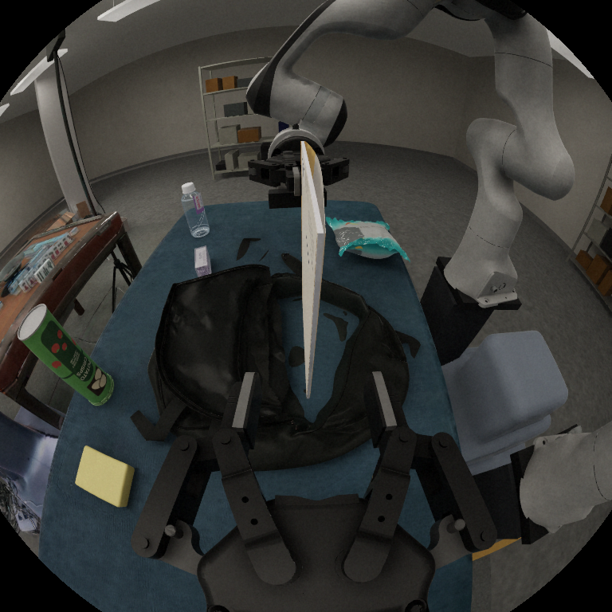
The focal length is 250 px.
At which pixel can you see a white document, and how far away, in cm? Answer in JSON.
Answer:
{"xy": [313, 198], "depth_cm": 11.7}

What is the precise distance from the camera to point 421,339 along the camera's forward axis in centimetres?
44.5

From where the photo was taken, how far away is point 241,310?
0.41 metres

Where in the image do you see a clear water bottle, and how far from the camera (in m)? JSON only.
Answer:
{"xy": [190, 206], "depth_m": 0.617}

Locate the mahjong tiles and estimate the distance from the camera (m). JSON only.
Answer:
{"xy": [52, 253], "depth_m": 0.702}

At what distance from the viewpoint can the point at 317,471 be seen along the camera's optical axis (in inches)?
11.56

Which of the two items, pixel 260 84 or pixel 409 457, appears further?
pixel 260 84

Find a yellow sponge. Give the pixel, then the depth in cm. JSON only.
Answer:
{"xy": [106, 473], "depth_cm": 23.4}

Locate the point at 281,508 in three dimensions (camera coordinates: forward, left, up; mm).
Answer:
(70, 9, -72)

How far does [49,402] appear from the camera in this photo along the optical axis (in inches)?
38.11

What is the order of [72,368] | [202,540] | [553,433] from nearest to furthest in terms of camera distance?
[202,540] → [72,368] → [553,433]

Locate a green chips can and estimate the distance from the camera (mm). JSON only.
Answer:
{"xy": [40, 341], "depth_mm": 209}

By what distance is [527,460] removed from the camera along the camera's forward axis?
242 millimetres

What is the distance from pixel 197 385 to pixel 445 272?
57.6 cm

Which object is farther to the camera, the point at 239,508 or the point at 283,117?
the point at 283,117

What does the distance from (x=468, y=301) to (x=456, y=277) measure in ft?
0.21

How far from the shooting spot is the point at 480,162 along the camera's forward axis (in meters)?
0.36

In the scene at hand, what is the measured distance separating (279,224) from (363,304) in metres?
0.41

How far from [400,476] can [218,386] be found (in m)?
0.28

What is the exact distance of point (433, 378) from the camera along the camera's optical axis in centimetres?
38.6

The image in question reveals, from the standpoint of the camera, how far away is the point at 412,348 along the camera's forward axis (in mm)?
427

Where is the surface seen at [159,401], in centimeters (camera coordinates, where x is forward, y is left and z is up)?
(32.8, 22.6, -14.7)
